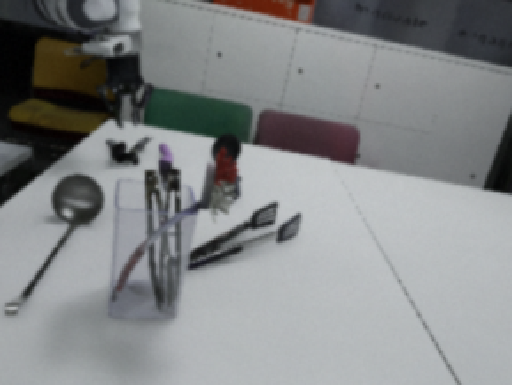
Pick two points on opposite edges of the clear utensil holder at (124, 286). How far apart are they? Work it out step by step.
Real span ≈ 22.1 cm
Opposite edges: (139, 181), (139, 344)
Span in pixels = 344 - 181 = 163 px
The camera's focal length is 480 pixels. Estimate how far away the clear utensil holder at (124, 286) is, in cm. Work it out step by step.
Depth = focal length * real span / span in pixels = 480 * 22.1 / 163 = 65.1 cm
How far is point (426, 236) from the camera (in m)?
1.165
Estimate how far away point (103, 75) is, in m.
2.607
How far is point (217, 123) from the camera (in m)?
2.155
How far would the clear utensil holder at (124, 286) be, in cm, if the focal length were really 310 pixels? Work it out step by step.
Depth = focal length * real span / span in pixels = 310 * 22.1 / 163 = 42.0 cm
